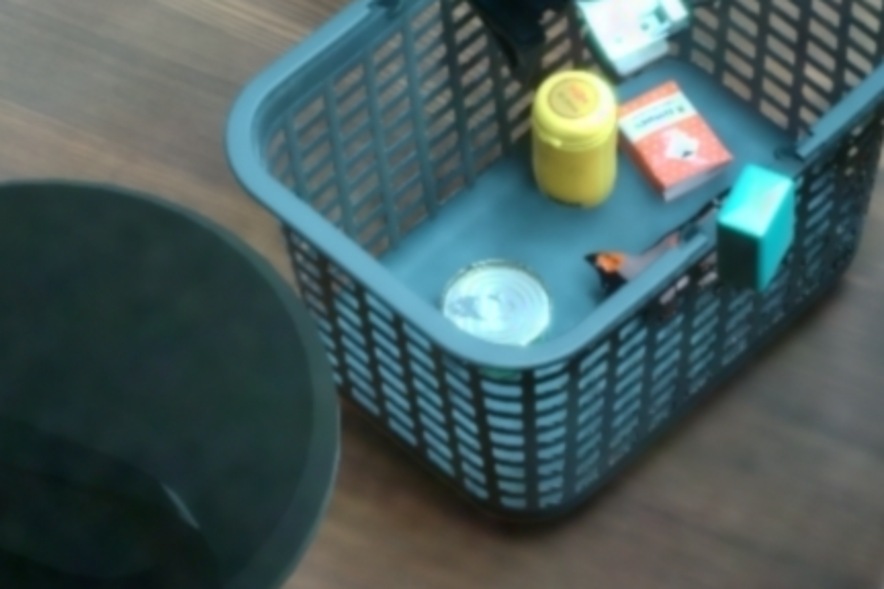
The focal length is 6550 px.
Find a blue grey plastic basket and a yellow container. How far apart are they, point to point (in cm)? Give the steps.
Blue grey plastic basket: at (469, 428), depth ≈ 425.2 cm
Yellow container: at (571, 111), depth ≈ 442.5 cm
Difference across the image ≈ 21.3 cm
Depth difference = 442.5 - 425.2 = 17.3 cm
Straight-line distance = √(difference across the image² + depth difference²) = √(21.3² + 17.3²) = 27.4 cm
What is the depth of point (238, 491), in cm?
270.5
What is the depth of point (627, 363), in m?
4.420
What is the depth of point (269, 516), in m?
2.698
